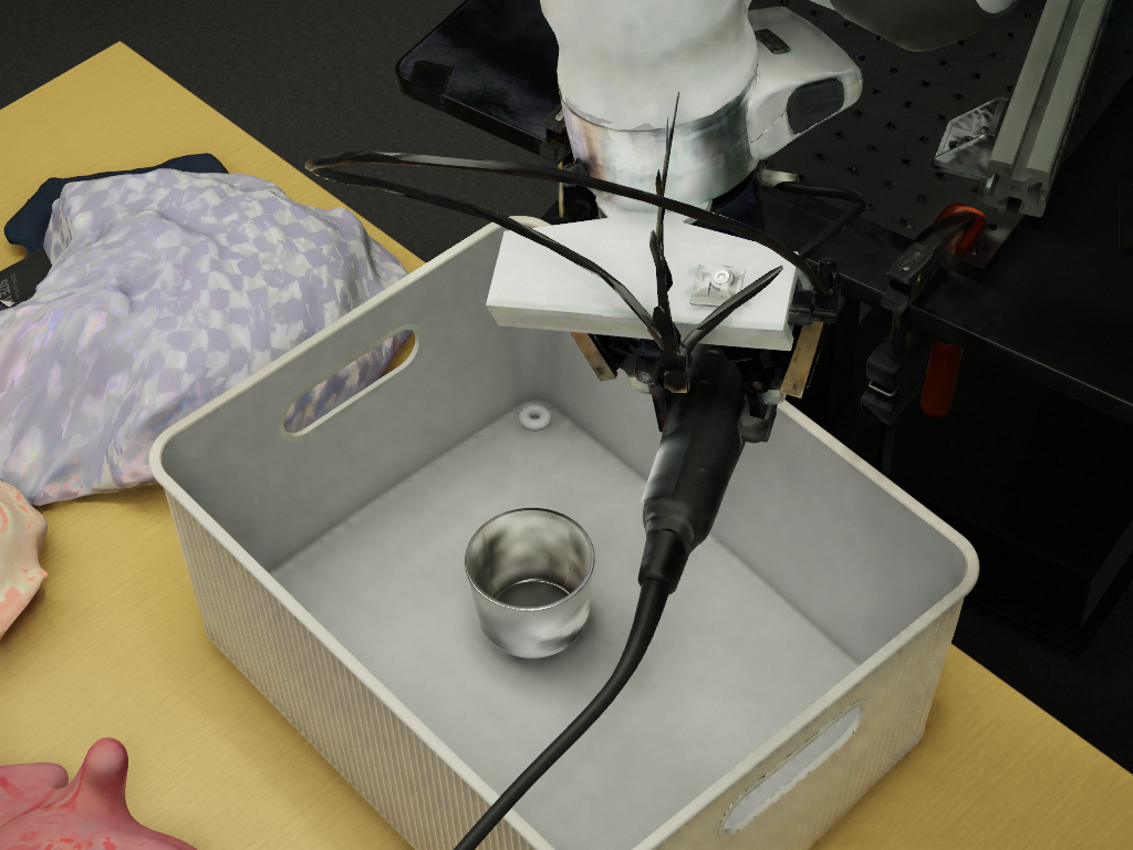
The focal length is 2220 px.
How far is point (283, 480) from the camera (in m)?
1.340
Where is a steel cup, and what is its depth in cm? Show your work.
Pixel: (503, 557)
Opposite edges: (529, 508), (529, 658)
Size in the image = 658 - 508 = 150 px
True size ≈ 8.9 cm
Depth = focal length * true size / size in the image = 2220 * 8.9 / 150 = 131.7 cm
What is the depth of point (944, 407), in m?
1.524
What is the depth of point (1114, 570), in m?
2.212
